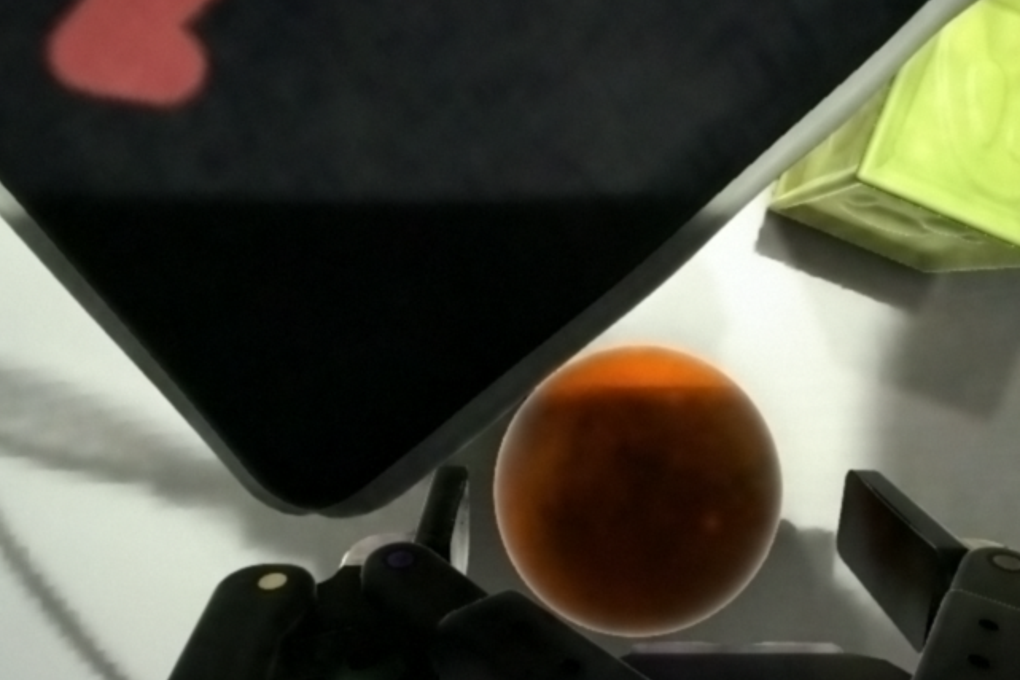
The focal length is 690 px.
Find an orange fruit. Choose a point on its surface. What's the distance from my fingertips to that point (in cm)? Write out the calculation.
Where the fingertips would meet: at (646, 480), depth ≈ 17.1 cm
Orange fruit: at (677, 515), depth ≈ 14.2 cm
Forward = object depth − fingertip depth = 14.2 − 17.1 = -2.9 cm
Right of the fingertips ≈ 0.2 cm
Down from the fingertips ≈ 0.3 cm
Distance = √(forward² + right² + down²) = √((-2.9)² + 0.2² + 0.3²) = 2.9 cm
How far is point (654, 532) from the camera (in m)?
0.143
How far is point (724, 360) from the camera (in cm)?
21.1
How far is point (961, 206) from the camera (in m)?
0.155
